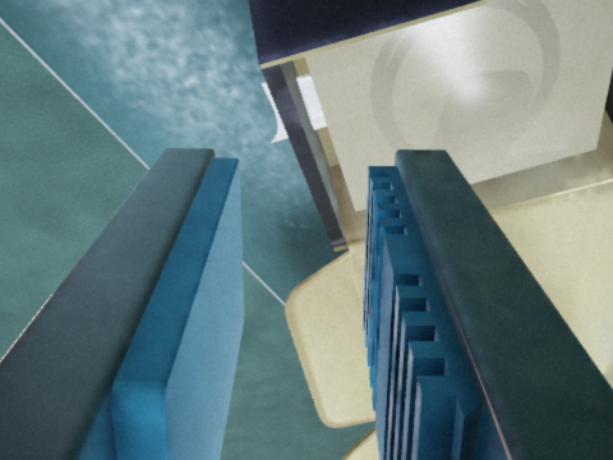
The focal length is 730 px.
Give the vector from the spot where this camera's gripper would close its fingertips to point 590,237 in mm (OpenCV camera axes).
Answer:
(96, 1, 160)

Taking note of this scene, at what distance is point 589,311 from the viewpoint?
0.269 metres

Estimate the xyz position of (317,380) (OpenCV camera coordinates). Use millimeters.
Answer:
(4, 54, 265)

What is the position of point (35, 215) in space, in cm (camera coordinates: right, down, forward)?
(-54.5, -3.0, 146.8)

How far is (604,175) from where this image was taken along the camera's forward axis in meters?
0.233

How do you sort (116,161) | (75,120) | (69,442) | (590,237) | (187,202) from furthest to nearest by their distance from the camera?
1. (116,161)
2. (75,120)
3. (590,237)
4. (187,202)
5. (69,442)

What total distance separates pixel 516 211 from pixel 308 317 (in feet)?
0.251

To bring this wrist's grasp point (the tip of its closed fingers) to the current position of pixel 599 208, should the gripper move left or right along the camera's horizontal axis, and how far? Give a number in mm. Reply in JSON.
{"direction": "right", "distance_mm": 96}

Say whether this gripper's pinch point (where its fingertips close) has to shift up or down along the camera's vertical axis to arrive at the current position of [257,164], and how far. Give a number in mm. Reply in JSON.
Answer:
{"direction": "up", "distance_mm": 24}

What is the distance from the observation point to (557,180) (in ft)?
0.774

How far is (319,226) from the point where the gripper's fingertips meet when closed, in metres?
0.207

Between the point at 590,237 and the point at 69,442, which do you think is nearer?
the point at 69,442

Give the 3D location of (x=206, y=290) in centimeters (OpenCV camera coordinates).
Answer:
(-0.8, 0.5, 5.8)

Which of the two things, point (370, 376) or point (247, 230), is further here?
point (247, 230)

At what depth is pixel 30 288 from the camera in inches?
66.54

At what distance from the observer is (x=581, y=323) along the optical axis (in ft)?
0.894

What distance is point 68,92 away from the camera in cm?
121.0

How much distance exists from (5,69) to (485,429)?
1239 millimetres

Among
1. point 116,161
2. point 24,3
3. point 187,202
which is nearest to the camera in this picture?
point 187,202

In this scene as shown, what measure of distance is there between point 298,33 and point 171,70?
5.7cm

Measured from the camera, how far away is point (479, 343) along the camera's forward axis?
1.76 inches

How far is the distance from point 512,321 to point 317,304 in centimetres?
20.0

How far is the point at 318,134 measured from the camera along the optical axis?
0.802 ft

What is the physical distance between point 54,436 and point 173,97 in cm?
19.6

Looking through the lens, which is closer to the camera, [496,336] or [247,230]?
[496,336]

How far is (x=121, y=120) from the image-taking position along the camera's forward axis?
22.8 cm

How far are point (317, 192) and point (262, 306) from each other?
1.737 meters
